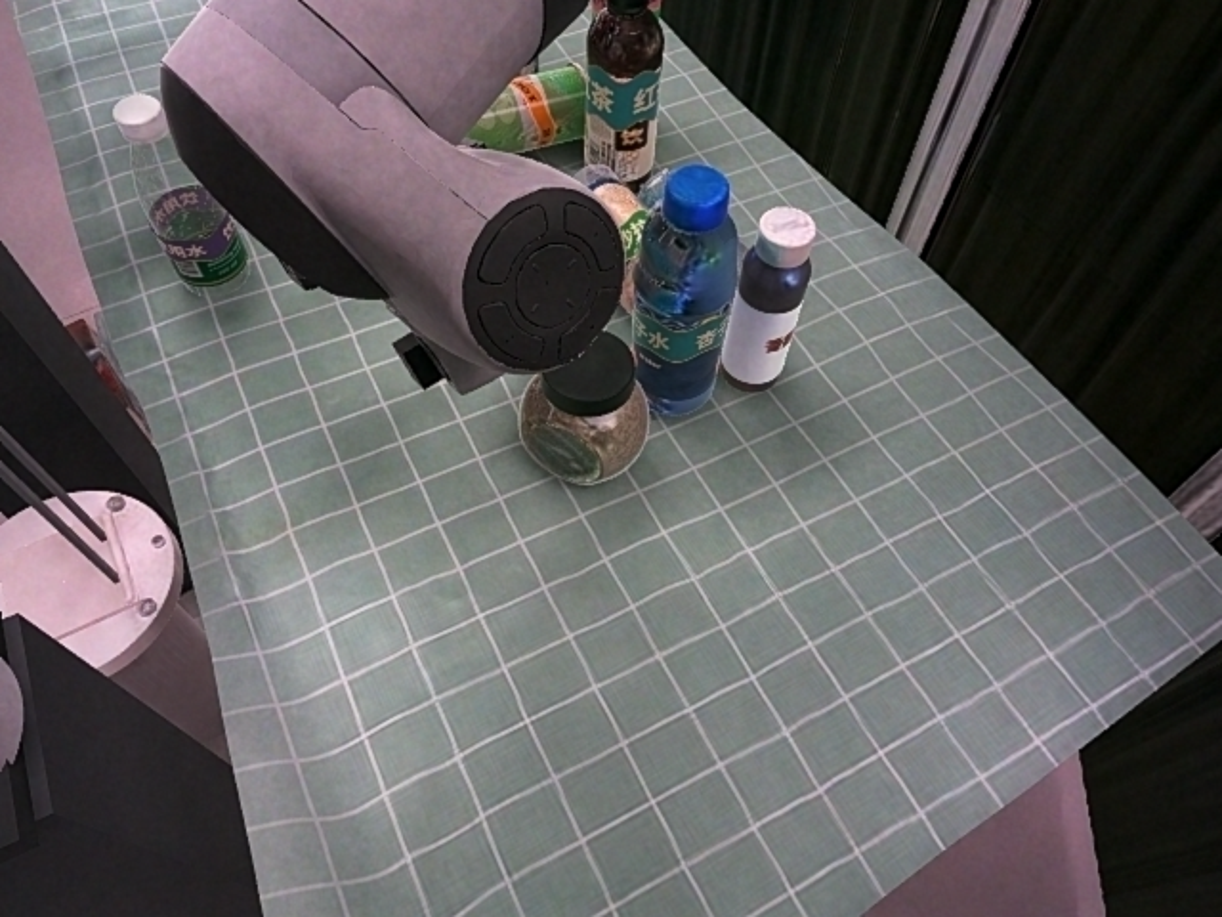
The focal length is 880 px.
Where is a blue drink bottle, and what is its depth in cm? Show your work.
Position in the image: (690, 327)
Opposite edges: (634, 302), (727, 317)
Size in the image = sqrt((727 - 634)^2 + (317 - 302)^2) = 94 px
Physical size: about 6.4 cm
Depth = focal length * physical size / size in the image = 880 * 6.4 / 94 = 59.9 cm
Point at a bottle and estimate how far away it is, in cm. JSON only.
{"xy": [781, 298], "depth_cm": 60.5}
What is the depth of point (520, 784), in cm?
53.2
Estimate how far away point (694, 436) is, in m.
0.67
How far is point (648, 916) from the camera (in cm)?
49.7
